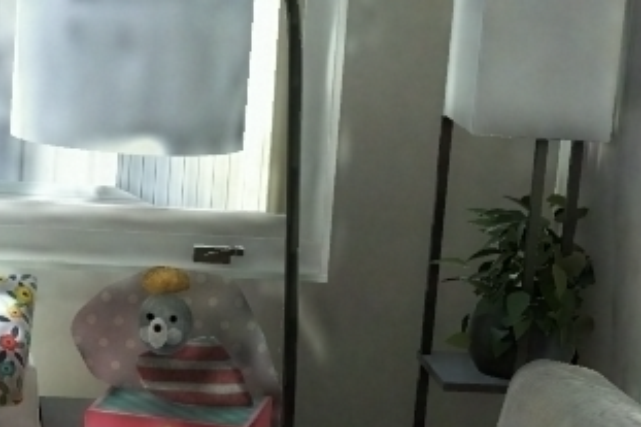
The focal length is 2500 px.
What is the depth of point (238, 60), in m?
3.69
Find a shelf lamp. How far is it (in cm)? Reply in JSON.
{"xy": [524, 46], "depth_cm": 375.3}
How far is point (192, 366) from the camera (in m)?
3.84
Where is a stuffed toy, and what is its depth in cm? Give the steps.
Location: (188, 364)
Endpoints: (138, 372), (205, 336)
Apparent size = √((205 − 138)² + (372 − 336)²) = 76 px
Actual size ≈ 11.7 cm
Depth = focal length × actual size ÷ apparent size = 2500 × 11.7 ÷ 76 = 384.9 cm
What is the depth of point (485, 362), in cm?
391.9
